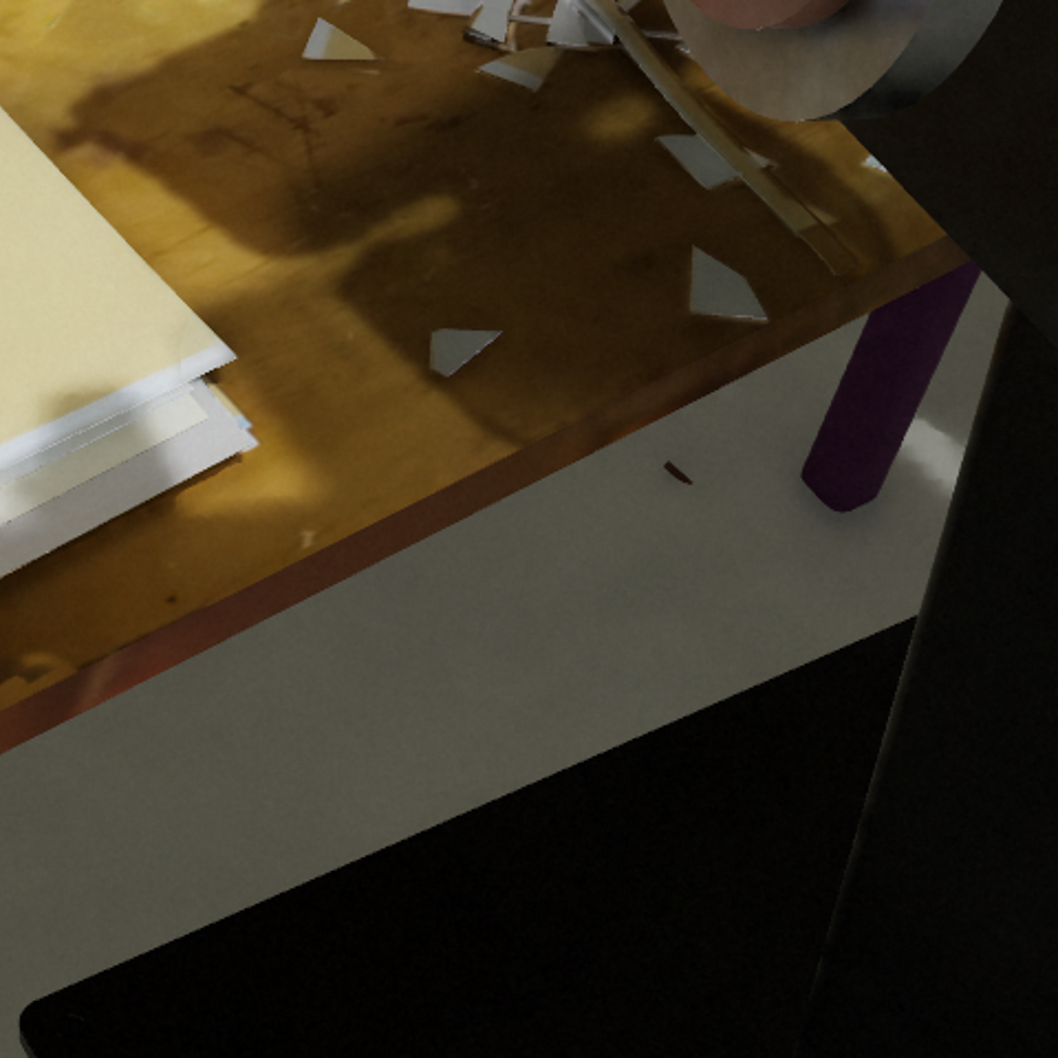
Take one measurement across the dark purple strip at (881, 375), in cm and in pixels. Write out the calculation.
Actual size ≈ 4.7 cm
Edges: (848, 360), (923, 394)
Apparent size = √((923 - 848)² + (394 - 360)²) = 82 px
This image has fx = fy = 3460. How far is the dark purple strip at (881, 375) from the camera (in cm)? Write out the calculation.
Depth = focal length · actual size / apparent size = 3460 · 4.7 / 82 = 198.3 cm
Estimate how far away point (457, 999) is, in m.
1.424
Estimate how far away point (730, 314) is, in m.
1.096
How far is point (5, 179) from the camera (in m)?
1.103
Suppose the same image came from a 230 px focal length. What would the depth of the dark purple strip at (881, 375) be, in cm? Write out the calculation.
Depth = focal length · actual size / apparent size = 230 · 4.7 / 82 = 13.2 cm
